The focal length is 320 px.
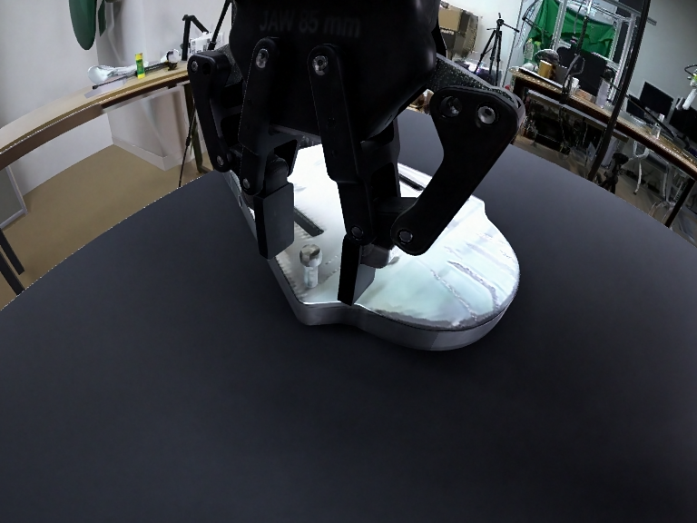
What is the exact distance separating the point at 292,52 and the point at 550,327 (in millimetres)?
218

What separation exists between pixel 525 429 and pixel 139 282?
25.1 cm

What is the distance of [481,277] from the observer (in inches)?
7.47

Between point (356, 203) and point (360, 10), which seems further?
point (356, 203)

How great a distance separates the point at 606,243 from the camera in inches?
10.89

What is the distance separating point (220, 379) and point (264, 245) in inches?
2.85

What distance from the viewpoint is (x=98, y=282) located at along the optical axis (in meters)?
0.180

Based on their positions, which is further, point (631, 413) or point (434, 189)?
point (631, 413)

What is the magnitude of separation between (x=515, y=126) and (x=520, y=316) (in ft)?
0.537

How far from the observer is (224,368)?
0.498 ft

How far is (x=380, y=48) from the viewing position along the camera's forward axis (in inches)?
2.97

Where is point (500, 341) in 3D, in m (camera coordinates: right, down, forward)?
(0.093, 0.049, 0.178)

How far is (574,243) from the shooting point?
0.267 metres

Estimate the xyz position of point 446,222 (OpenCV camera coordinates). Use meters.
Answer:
(0.029, -0.012, 0.092)

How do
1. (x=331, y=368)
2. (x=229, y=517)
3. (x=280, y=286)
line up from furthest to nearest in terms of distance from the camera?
(x=280, y=286)
(x=331, y=368)
(x=229, y=517)

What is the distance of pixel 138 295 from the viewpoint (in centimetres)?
17.8

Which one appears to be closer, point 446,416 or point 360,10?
point 360,10

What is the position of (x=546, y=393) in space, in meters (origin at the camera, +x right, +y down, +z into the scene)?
(0.115, 0.077, 0.151)

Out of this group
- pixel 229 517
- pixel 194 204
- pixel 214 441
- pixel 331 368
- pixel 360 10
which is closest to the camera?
pixel 360 10

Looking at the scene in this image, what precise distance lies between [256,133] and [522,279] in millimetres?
210

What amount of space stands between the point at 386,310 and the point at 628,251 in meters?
0.323

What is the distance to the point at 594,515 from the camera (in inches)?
3.69

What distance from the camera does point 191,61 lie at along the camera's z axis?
11.1 cm
